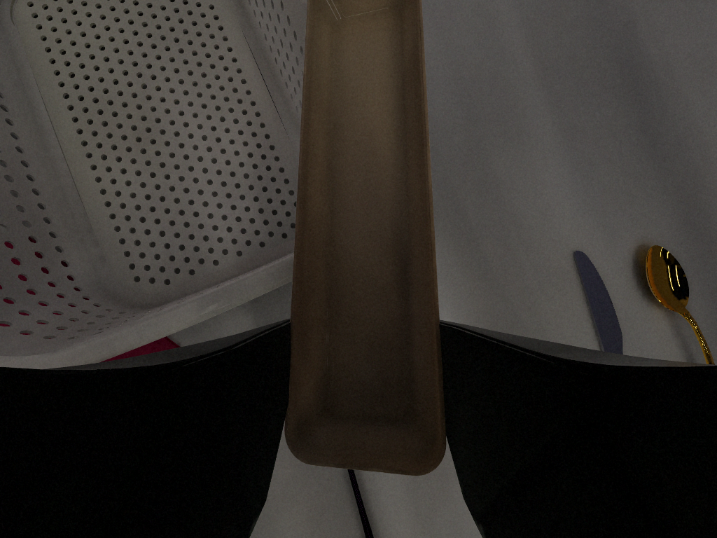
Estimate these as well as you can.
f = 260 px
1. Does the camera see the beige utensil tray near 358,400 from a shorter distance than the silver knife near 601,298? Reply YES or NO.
YES
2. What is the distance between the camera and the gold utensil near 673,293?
244 millimetres
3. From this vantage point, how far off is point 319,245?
107 millimetres
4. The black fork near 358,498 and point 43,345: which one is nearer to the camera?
Point 43,345
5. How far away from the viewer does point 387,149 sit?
114 millimetres
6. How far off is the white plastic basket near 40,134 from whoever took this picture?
200 millimetres
